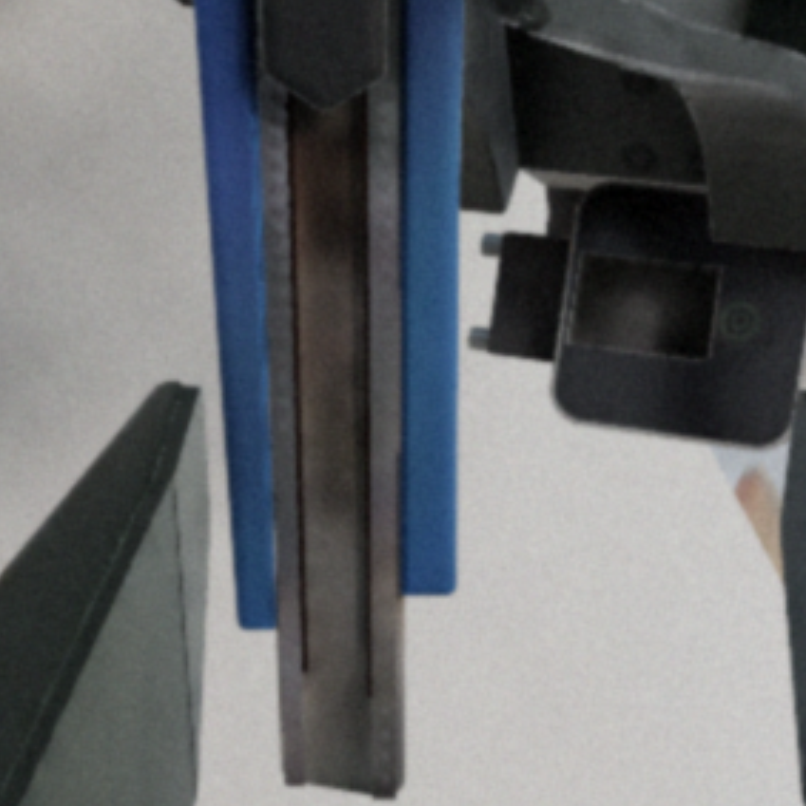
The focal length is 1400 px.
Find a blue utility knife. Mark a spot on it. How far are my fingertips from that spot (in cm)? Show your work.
Where the fingertips would meet: pixel (499, 555), depth ≈ 10.3 cm
Blue utility knife: pixel (297, 21), depth ≈ 9.1 cm
Ahead = object depth - fingertip depth = 9.1 - 10.3 = -1.2 cm
Right of the fingertips ≈ -1.4 cm
Down from the fingertips ≈ -3.5 cm
Total distance = √(ahead² + right² + down²) = √((-1.2)² + (-1.4)² + (-3.5)²) = 4.0 cm
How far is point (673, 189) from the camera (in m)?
0.23
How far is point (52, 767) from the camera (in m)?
0.06
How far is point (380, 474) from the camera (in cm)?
10.9
